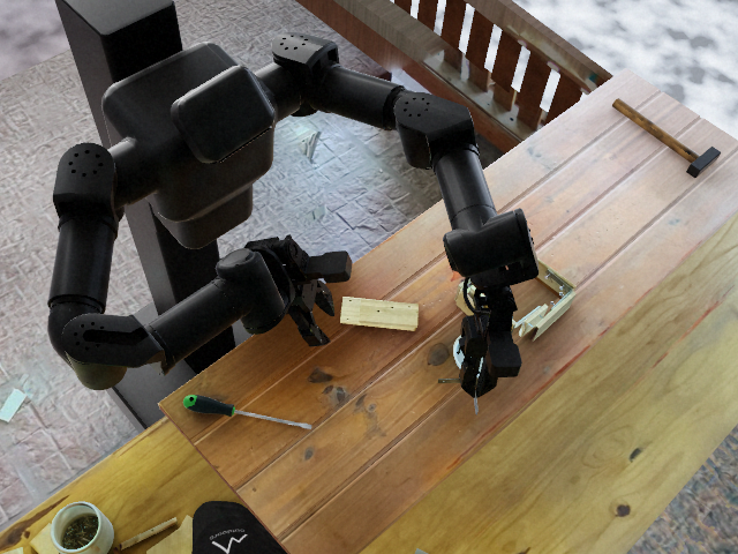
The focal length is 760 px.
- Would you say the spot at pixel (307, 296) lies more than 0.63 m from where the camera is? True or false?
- True.
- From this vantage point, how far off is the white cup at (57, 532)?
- Roughly 1.40 m.
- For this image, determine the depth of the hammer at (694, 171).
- Roughly 1.82 m from the viewpoint.
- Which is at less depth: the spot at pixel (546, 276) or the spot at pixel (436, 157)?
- The spot at pixel (436, 157) is nearer.
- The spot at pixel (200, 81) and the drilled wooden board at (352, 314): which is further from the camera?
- The drilled wooden board at (352, 314) is farther.
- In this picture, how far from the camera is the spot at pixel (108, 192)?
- Depth: 1.20 m.
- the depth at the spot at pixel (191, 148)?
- Depth: 1.23 m.
